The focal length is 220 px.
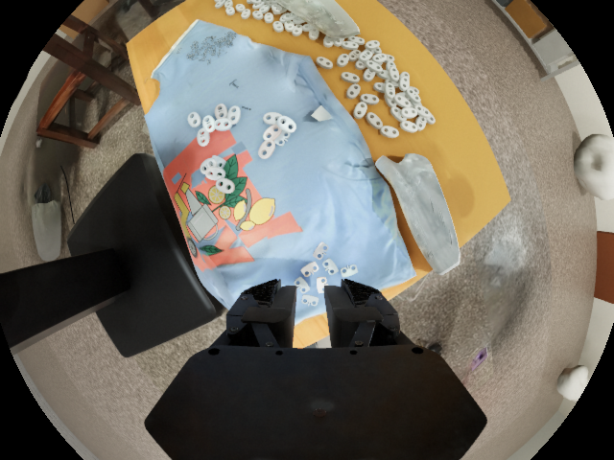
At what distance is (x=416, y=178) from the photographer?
19.1 centimetres

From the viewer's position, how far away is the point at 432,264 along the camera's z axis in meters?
0.196

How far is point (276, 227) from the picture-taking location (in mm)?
230

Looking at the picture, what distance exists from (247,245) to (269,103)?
16.2 centimetres

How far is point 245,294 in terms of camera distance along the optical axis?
14.6 centimetres

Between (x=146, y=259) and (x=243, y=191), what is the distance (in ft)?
1.673

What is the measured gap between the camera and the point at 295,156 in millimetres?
224

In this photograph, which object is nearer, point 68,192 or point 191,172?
point 191,172

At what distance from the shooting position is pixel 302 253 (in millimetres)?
231

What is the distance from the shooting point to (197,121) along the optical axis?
214 millimetres

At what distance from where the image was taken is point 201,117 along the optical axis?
0.716 feet

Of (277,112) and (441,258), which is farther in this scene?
(277,112)

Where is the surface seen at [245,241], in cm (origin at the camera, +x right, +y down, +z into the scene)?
(-6.6, 1.2, 23.0)

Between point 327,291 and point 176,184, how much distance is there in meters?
0.206

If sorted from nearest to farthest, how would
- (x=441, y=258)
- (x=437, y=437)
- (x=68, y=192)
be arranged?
(x=437, y=437) < (x=441, y=258) < (x=68, y=192)

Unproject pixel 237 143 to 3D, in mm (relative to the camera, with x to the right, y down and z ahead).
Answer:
(-76, -95, 222)

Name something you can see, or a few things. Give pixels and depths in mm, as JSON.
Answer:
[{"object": "translucent plastic bag", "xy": [443, 247], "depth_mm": 195}, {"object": "wooden chair", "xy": [110, 76], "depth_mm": 460}]

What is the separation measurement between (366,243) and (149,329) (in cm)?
72.0
